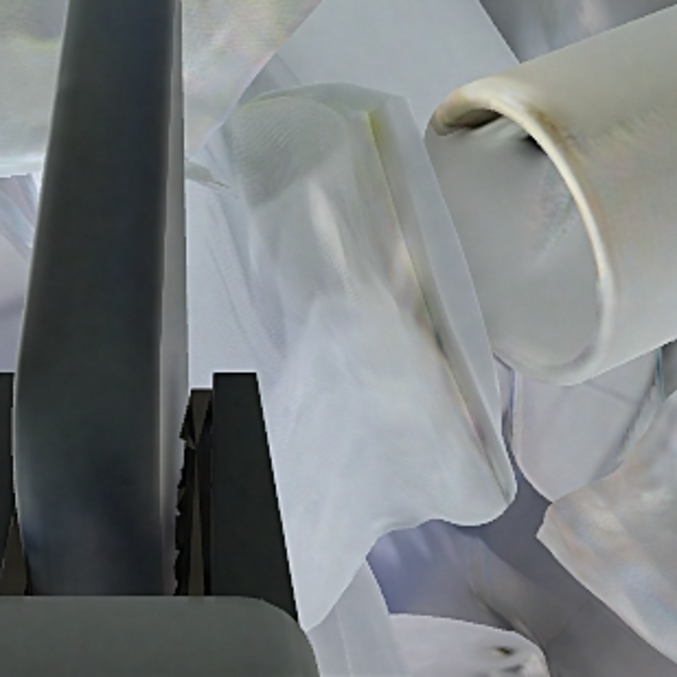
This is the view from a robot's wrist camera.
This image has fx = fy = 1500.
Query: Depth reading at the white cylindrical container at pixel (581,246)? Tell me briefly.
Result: That's 0.490 m.
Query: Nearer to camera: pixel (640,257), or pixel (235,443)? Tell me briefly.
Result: That would be pixel (235,443).
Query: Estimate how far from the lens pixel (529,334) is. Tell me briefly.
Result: The camera is 0.468 m from pixel (529,334).
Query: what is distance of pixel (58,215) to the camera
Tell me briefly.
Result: 0.111 m from the camera.
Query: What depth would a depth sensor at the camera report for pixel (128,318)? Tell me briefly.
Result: Approximately 0.103 m.
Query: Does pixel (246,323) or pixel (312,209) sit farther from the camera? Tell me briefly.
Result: Pixel (246,323), I'd say.
